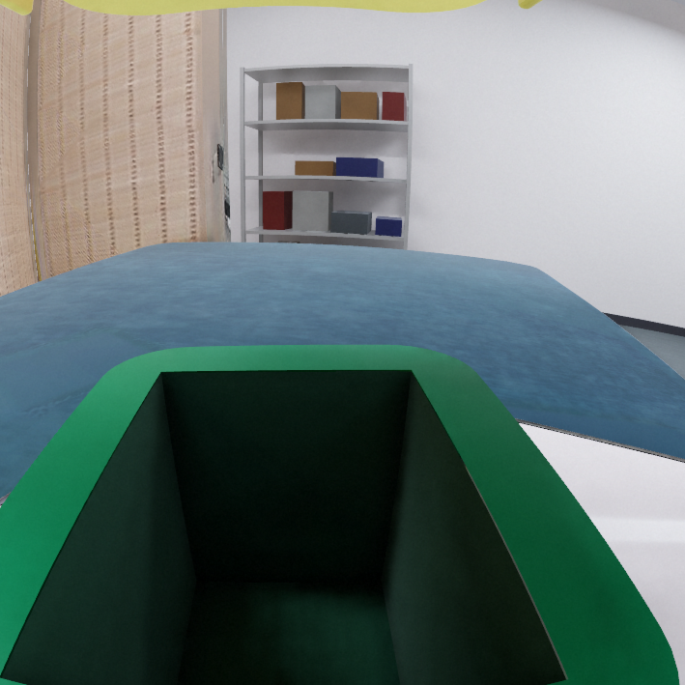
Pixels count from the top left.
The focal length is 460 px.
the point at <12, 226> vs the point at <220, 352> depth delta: 0.640m
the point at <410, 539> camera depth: 0.078m
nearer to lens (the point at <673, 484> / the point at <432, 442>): The point at <432, 442>
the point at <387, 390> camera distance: 0.083m
